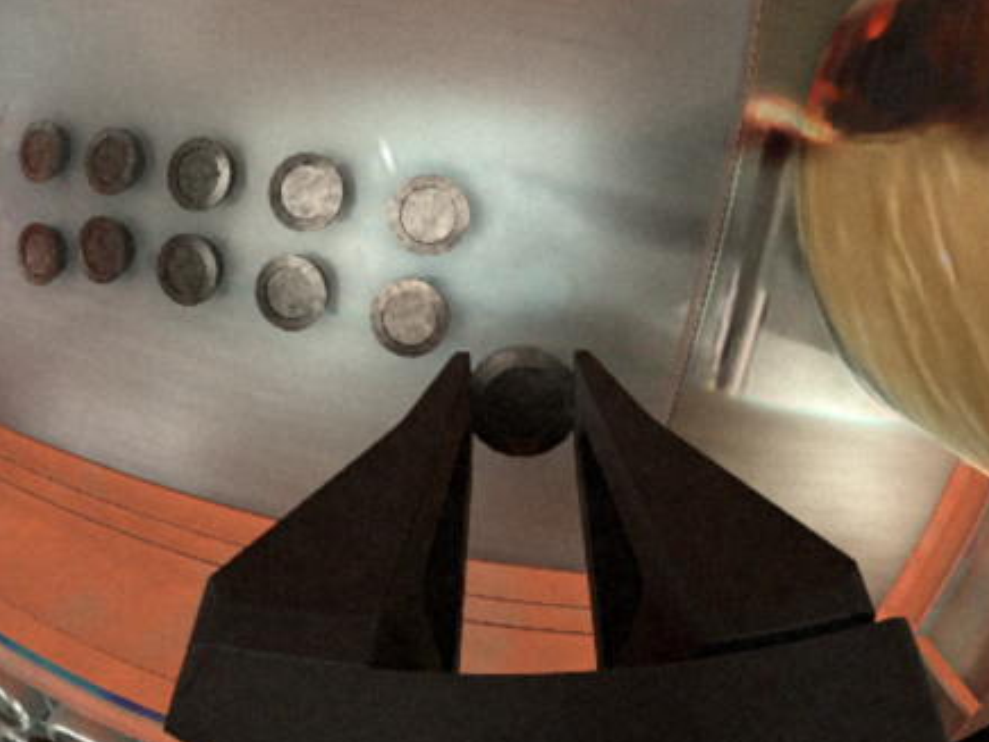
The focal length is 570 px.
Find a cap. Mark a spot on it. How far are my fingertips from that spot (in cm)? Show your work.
Where the fingertips would meet: at (522, 373), depth ≈ 12.0 cm
Cap: at (418, 327), depth ≈ 16.9 cm
Ahead = object depth − fingertip depth = 16.9 − 12.0 = 4.9 cm
Right of the fingertips ≈ -2.9 cm
Down from the fingertips ≈ -0.7 cm
Distance = √(ahead² + right² + down²) = √(4.9² + (-2.9)² + (-0.7)²) = 5.7 cm
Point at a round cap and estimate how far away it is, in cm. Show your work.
Pixel: (411, 218)
Opposite edges: (387, 215), (468, 215)
Span in the image = 468 − 387 = 81 px
Real span ≈ 2.3 cm
Depth = focal length × real span ÷ span in the image = 570 × 2.3 ÷ 81 = 16.2 cm
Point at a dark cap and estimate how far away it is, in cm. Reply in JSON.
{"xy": [525, 420], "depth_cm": 11.6}
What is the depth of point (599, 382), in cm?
9.7
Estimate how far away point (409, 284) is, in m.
0.17
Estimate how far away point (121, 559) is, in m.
0.15
